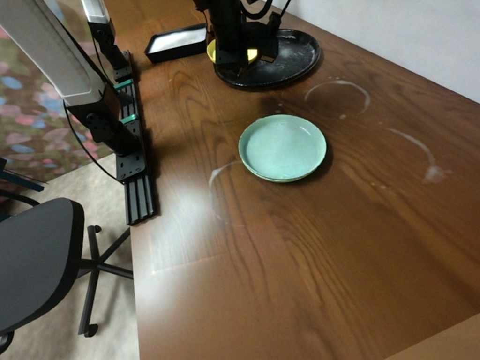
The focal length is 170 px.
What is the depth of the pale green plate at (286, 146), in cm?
35.9
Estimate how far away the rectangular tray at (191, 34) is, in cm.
71.0
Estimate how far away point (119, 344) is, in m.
0.869
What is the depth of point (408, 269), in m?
0.250
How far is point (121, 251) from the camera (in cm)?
111.5
